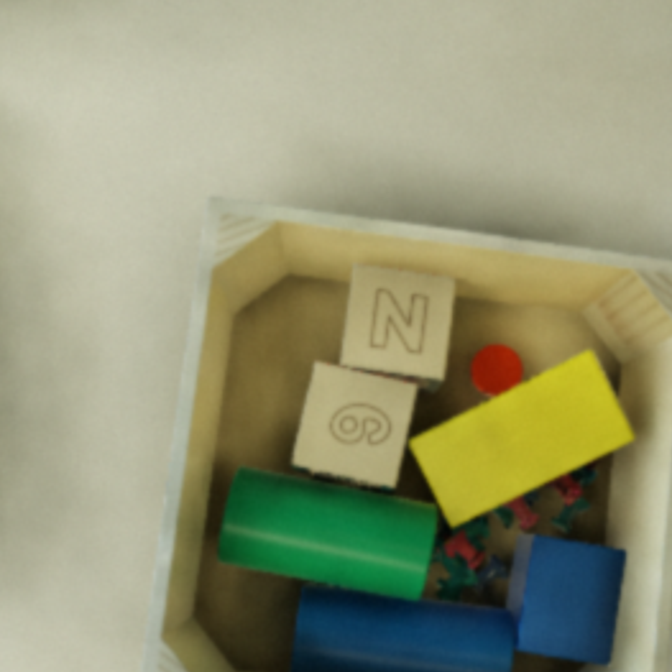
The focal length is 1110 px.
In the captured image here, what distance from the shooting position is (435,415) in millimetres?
338

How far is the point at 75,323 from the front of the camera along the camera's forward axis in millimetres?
346

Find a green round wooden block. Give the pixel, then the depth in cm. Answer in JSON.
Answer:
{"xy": [346, 545], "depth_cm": 29.5}

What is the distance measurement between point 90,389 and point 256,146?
0.299ft

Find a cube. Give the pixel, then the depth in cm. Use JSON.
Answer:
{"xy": [379, 320], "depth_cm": 31.2}

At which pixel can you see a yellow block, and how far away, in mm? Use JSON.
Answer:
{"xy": [468, 456], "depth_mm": 304}

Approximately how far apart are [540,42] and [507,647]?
7.62 inches

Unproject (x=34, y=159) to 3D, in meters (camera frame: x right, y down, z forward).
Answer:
(-0.091, -0.053, 0.354)

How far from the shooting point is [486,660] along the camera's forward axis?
298mm

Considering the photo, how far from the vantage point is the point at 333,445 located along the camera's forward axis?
0.306m

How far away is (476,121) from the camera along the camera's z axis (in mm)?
358

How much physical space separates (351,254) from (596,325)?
0.084 metres

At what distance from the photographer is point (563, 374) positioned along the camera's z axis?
0.972ft

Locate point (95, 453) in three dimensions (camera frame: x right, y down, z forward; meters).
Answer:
(-0.071, 0.036, 0.339)

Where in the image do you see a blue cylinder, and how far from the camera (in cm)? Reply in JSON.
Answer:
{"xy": [450, 642], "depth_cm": 29.9}

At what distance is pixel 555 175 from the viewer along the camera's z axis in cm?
35.5

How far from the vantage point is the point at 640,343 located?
0.314 m
